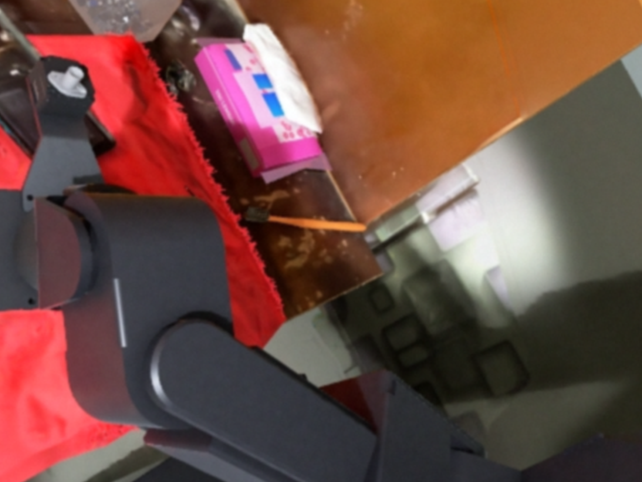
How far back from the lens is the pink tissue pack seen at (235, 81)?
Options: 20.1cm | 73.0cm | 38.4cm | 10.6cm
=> 73.0cm
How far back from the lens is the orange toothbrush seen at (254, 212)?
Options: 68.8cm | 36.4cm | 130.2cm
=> 68.8cm
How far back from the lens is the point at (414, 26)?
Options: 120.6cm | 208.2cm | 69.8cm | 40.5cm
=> 69.8cm
